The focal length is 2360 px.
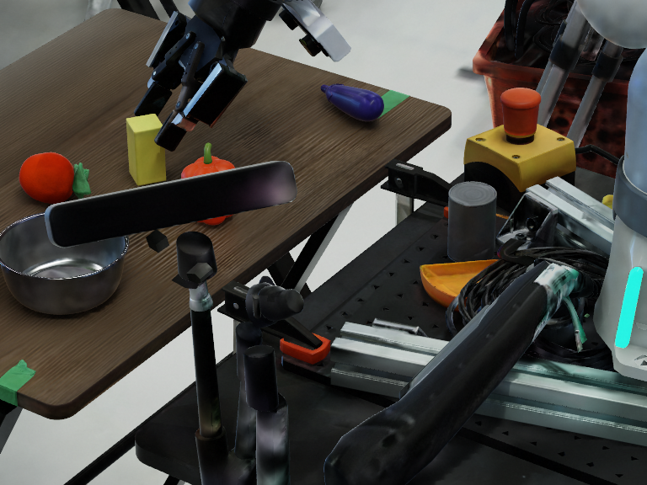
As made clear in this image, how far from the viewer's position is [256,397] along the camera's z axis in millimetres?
1676

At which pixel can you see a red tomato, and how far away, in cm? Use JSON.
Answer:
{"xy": [62, 180], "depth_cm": 221.1}

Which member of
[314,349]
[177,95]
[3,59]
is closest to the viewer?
[314,349]

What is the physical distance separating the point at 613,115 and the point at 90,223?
1995 millimetres

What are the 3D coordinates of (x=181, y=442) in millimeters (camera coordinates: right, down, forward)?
(-114, 161, 1894)

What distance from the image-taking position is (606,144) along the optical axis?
3570mm

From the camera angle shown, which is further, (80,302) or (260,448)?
(80,302)

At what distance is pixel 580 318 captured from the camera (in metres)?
1.983

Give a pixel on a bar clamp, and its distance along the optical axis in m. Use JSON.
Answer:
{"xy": [401, 181], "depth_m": 2.188}

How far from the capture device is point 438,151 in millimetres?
3761

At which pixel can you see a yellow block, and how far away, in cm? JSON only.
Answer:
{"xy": [143, 141], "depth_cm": 223.5}

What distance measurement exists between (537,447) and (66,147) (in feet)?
2.200

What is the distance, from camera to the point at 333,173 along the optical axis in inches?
89.68

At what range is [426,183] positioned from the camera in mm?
2180

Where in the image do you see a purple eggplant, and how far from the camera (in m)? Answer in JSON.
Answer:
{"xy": [364, 110], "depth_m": 2.338}

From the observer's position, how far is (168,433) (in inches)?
74.99

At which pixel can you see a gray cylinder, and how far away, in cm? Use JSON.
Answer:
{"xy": [470, 198], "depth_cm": 207.9}

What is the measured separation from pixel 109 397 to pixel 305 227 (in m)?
1.054

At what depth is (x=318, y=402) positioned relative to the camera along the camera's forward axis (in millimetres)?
1941

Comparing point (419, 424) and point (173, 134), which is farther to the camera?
point (173, 134)

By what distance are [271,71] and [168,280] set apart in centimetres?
41.9

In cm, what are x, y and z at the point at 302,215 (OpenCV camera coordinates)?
(-1.9, -2.5, 220.9)
